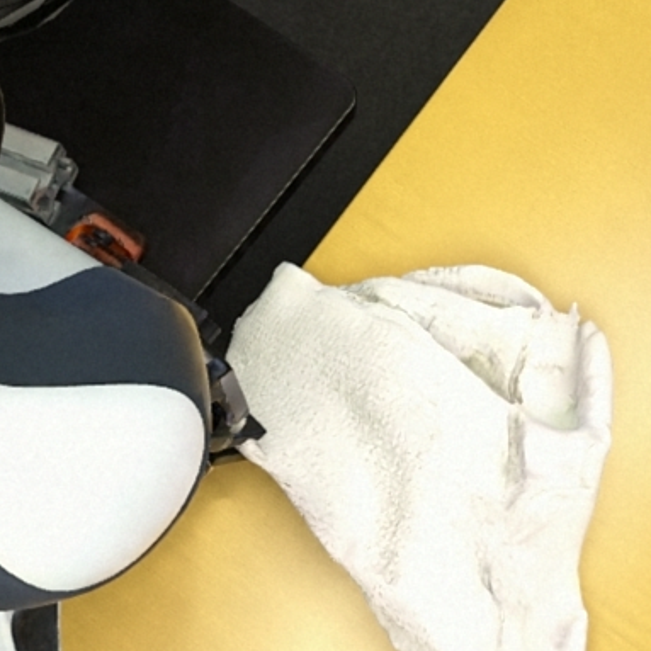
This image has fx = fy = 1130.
Input: is the point at (583, 432) closer than 390 millimetres to the camera
Reply YES or NO.
Output: NO.
Input: Work out how far the point at (114, 288) is from the camera's viewpoint. Measure in millimeters. Answer in a sentence.
Output: Measured from the camera, the point at (114, 288) is 298 millimetres away.
Input: am i right that the point at (475, 418) is further from camera than the point at (118, 515)
Reply YES or NO.
Output: YES.
Input: what is distance of the point at (514, 322) to the camera
Measure in millimeters. Answer in a sentence.
Output: The distance from the camera to the point at (514, 322) is 615 millimetres.
Input: The point at (48, 94) is how far from the camera? Measure in millimeters. Answer in a sentence.
Output: The point at (48, 94) lies at roughly 715 millimetres from the camera.
Input: Compute the depth of the white cloth near (476, 492) in camera coordinates. Measure in millimeters. Answer in a sentence.
Output: The photo places the white cloth near (476, 492) at a depth of 585 millimetres.
